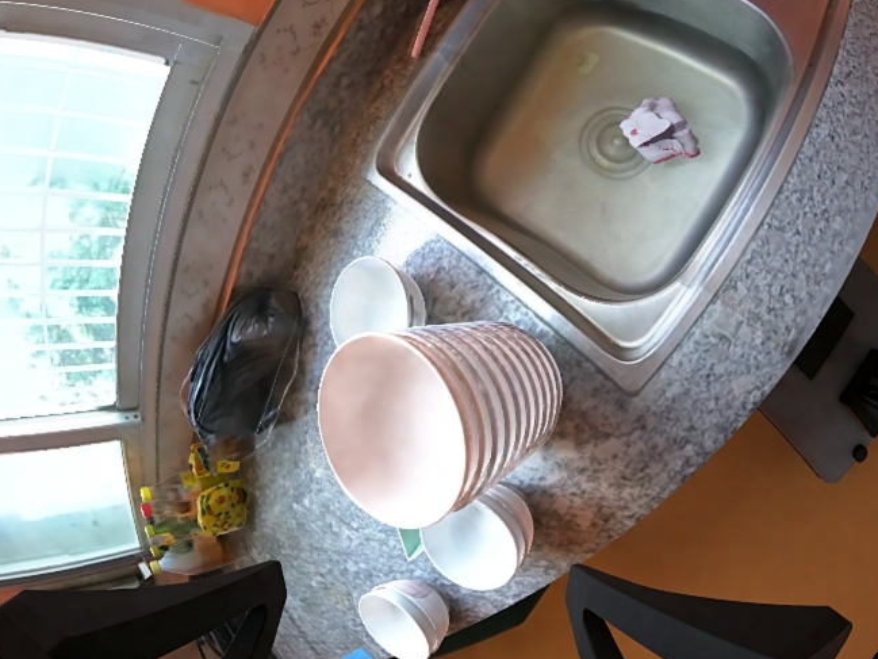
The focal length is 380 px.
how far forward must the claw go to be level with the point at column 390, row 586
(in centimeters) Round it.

30cm

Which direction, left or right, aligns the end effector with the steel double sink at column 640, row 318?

Right

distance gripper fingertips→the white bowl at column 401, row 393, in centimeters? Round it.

17cm

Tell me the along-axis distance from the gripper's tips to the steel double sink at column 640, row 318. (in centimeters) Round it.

22cm

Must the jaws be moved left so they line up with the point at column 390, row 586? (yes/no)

Yes

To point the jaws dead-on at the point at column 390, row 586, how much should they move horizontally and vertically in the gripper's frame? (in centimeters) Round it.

5cm left, then 25cm down

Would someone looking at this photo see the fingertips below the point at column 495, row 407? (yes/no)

Yes

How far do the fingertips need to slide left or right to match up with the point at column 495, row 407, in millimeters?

35mm right

